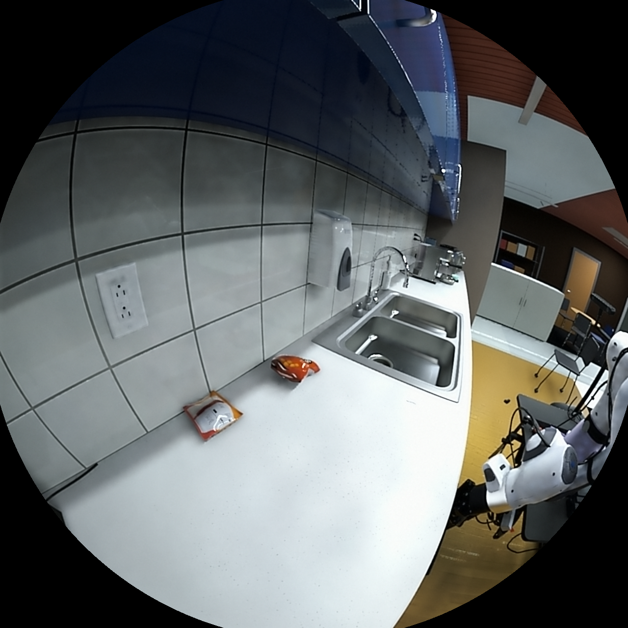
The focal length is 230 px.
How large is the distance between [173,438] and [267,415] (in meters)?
0.236

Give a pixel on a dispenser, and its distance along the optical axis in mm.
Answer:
[347,266], 702 mm

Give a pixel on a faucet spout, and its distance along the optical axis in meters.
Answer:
(380, 250), 0.921 meters

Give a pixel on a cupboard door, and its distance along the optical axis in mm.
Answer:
(424, 89), 129 mm

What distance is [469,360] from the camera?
0.741m

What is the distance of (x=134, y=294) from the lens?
0.976 feet

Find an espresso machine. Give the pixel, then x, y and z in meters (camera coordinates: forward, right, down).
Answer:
(434,256), at (1.611, 0.984, -0.465)

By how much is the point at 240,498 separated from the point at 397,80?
592 mm

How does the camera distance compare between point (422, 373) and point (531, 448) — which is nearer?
point (531, 448)

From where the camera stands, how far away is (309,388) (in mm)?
594

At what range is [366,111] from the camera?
0.801 feet

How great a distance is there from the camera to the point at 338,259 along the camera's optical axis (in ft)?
2.213

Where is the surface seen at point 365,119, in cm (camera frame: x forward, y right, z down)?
(27.7, 8.8, -33.1)

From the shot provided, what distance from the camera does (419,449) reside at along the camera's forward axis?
1.366ft

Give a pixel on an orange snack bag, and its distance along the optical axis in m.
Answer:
(295,367), 0.590 m

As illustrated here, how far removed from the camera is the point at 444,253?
5.084 ft

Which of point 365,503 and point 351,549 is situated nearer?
point 351,549

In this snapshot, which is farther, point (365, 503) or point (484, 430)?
point (484, 430)

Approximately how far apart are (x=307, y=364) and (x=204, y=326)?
29.7 centimetres

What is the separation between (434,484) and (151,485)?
57.8 centimetres

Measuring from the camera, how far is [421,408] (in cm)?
53.4

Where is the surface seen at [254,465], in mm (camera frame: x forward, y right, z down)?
(370, -120, 305)
